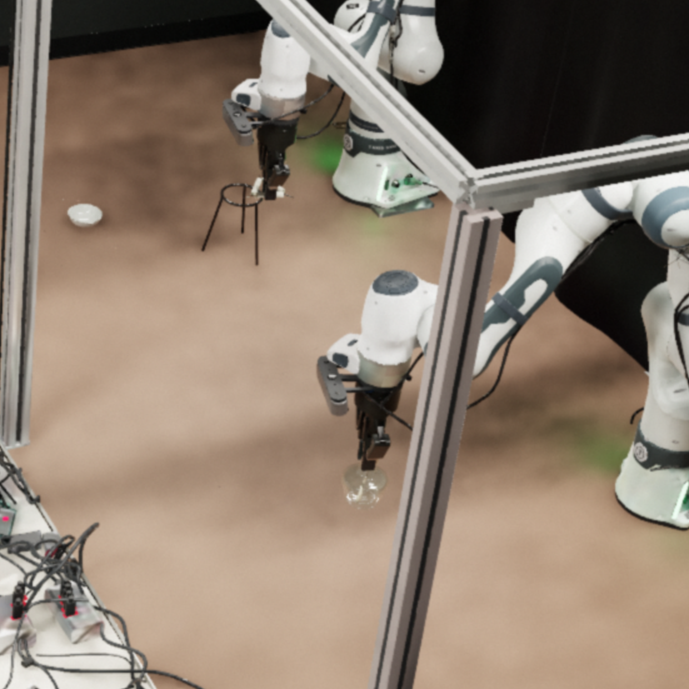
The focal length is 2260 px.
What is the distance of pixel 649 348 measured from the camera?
148.12 inches

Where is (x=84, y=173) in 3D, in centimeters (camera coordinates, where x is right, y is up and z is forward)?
(-52.4, 34.5, 455.7)

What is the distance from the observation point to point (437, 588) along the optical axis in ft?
12.01

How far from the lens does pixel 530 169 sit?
239.3 cm

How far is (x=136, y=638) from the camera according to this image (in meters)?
3.48

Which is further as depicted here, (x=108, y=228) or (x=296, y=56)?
(x=108, y=228)

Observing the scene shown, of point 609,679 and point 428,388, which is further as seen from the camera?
point 609,679

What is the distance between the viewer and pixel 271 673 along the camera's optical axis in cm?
345.3

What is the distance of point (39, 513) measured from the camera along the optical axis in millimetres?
3699

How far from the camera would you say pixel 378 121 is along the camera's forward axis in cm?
247.6

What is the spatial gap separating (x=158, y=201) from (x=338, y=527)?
1018mm

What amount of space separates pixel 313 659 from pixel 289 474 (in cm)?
45.2

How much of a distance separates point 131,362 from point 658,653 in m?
1.10

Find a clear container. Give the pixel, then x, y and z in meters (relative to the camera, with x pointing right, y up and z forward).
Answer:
(369, 495), at (0.041, -0.248, 3.699)

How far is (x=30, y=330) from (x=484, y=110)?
4.161 feet

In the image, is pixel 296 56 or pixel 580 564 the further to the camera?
pixel 296 56

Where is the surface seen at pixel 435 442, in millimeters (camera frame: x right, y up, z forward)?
(101, -108, 2506)

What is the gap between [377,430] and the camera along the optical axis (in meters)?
3.62
